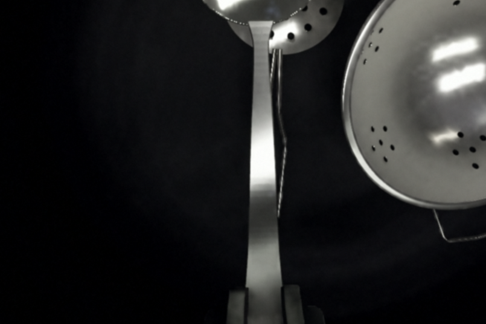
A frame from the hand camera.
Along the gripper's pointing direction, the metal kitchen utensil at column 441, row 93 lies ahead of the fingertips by 70 mm.
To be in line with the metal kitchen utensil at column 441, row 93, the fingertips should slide 85 mm right.
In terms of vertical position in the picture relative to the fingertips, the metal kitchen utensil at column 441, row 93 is further up.
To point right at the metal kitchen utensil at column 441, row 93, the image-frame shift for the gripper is up.
